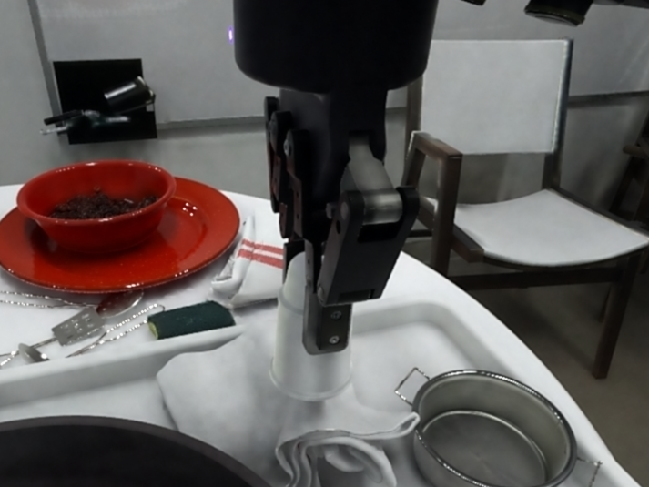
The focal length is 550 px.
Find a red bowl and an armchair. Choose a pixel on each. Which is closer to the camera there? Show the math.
Red bowl: pixel (110, 238), depth ≈ 54.8 cm
Armchair: pixel (504, 78), depth ≈ 151.2 cm
Comparison: 54.8 < 151.2
Answer: red bowl
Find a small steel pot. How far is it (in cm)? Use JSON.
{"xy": [483, 453], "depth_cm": 36.8}
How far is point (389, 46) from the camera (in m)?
0.18
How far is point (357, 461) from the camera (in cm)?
31.7
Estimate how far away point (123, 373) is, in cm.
41.0
